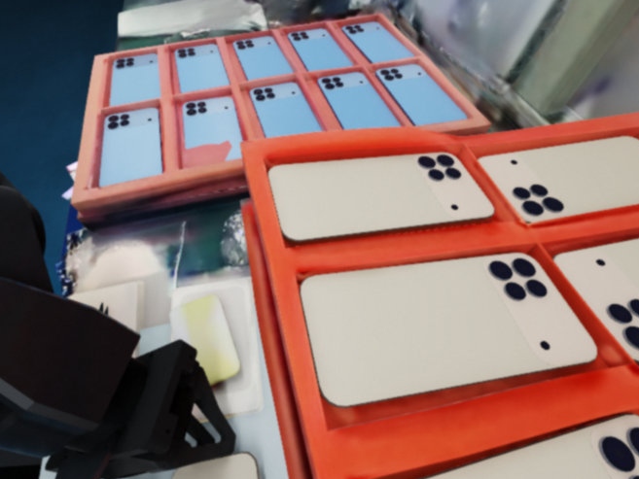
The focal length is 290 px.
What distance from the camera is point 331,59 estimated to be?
577 millimetres

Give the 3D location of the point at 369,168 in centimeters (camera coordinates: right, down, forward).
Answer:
(3.7, -5.1, 25.5)

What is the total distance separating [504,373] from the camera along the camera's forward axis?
155 millimetres

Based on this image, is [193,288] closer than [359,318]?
No

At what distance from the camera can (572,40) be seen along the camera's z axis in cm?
42.5

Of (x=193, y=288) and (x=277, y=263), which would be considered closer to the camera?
(x=277, y=263)

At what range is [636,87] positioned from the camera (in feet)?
1.319

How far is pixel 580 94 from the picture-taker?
460mm

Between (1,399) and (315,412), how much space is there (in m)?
0.132

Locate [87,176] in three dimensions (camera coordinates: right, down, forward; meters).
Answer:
(-0.294, -0.072, 0.356)

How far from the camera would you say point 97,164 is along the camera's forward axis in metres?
0.376

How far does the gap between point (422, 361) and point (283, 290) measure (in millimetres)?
86

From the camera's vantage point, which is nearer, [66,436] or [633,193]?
[66,436]

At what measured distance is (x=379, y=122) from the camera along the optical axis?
1.496ft

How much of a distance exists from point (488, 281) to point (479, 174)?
11.0 centimetres

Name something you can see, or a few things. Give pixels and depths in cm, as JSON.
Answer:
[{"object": "blue phone", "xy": [129, 78], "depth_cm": 51.8}, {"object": "cream-white phone", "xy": [533, 190], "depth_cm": 25.6}, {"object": "red tray", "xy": [196, 180], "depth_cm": 36.0}]

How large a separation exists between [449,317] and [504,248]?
0.248 ft

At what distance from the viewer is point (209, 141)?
1.384ft
